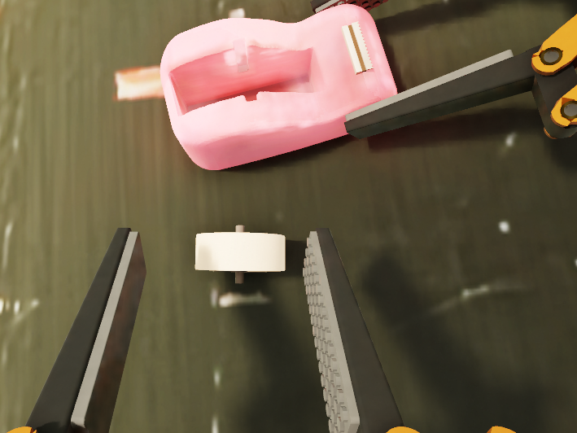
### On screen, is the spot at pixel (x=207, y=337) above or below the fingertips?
Below.

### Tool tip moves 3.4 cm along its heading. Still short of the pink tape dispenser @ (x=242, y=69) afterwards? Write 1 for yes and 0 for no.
1

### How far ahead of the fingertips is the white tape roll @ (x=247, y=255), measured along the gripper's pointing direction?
About 0.9 cm.

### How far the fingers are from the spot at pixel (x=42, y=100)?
About 15.0 cm.

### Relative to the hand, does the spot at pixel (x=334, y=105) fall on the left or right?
Right.

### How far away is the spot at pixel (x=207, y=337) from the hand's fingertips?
About 7.4 cm.

